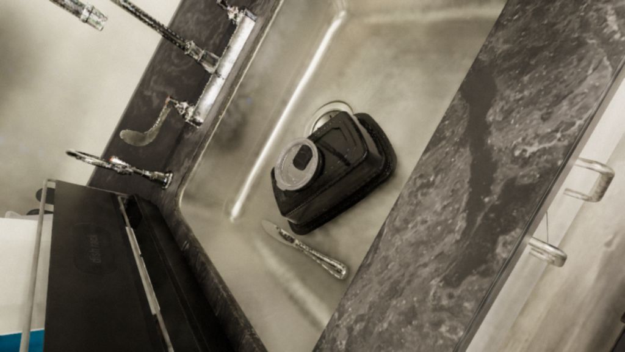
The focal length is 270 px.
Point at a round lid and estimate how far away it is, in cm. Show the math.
Pixel: (294, 165)
Opposite edges: (297, 137), (297, 190)
Span in the image = 190 - 137 = 53 px
Physical span: about 8.8 cm
Distance from the camera = focal length * physical span / span in the image = 270 * 8.8 / 53 = 44.8 cm
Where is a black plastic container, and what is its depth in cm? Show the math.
Pixel: (343, 185)
Opposite edges: (279, 209), (383, 131)
Span in the image = sqrt((383 - 279)^2 + (209 - 131)^2) = 130 px
Physical span: about 21.2 cm
Distance from the camera = focal length * physical span / span in the image = 270 * 21.2 / 130 = 44.0 cm
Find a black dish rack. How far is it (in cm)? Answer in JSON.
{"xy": [80, 296], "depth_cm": 25.5}
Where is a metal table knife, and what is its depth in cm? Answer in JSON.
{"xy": [335, 268], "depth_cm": 39.8}
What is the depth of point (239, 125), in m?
0.55
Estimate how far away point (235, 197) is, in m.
0.60
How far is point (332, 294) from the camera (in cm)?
40.0
